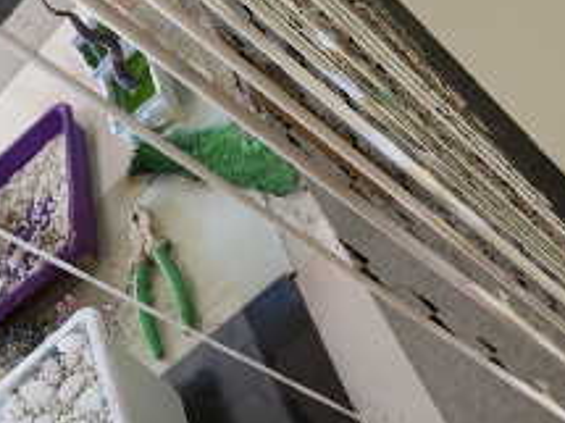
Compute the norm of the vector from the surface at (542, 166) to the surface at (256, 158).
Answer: That's roughly 95.8 cm.
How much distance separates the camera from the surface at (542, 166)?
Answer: Maybe 168.6 cm.
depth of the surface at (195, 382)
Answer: About 77.5 cm from the camera.
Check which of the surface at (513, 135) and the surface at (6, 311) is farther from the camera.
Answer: Farther: the surface at (513, 135)
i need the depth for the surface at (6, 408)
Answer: Estimated at 73.0 cm.
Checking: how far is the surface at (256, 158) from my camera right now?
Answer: Roughly 85.3 cm.
